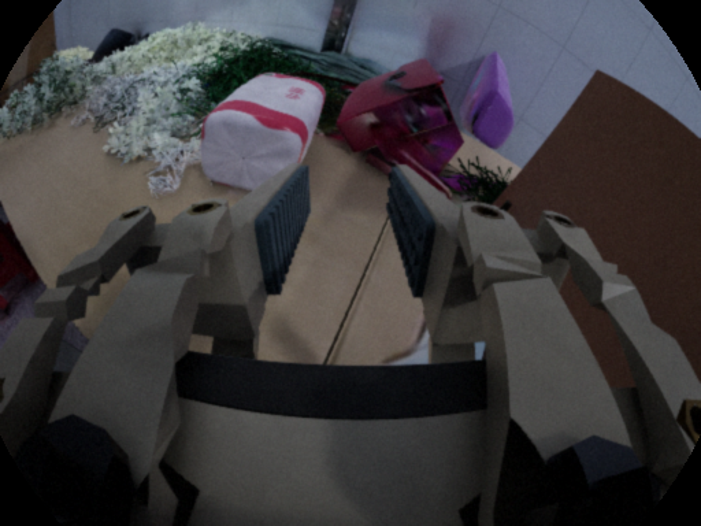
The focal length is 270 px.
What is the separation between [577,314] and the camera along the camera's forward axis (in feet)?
0.376

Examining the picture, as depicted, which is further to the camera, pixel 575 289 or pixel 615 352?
pixel 575 289

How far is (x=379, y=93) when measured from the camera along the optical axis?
30.8cm

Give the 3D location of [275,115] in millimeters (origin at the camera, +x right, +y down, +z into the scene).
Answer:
(-61, -120, 192)

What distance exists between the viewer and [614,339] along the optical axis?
8.2 centimetres

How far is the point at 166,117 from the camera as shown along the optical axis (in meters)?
0.266

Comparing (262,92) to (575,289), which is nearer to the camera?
(575,289)

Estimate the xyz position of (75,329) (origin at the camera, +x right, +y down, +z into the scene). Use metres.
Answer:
(-1.103, 0.267, 0.651)

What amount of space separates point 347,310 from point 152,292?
0.190 m

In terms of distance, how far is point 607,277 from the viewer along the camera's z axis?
0.024 metres

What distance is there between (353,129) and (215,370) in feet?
1.084

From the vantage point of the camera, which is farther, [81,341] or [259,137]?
[81,341]

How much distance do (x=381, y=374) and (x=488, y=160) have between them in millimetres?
568

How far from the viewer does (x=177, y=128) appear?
0.272 metres

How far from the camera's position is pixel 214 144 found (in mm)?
202

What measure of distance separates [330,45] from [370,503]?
26.30 inches

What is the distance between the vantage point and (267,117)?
187mm
